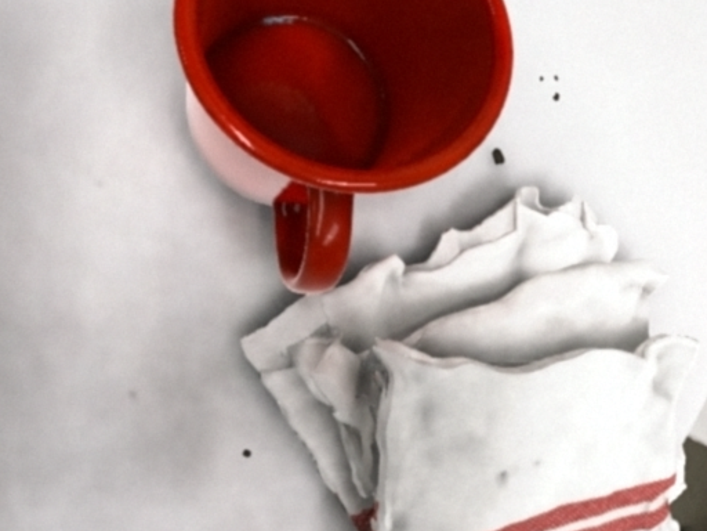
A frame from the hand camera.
Query: camera to the red mug at (370,80) distance pls
Answer in mm. Leave out the unit.
Result: 217
Query: Depth reading at the spot at (615,488) in mm? Leave out the unit.
Result: 209
Query: How much further from the lens than the white cloth at (501,468) is the spot at (478,191) in mm? Leave out the unit.
Result: 45
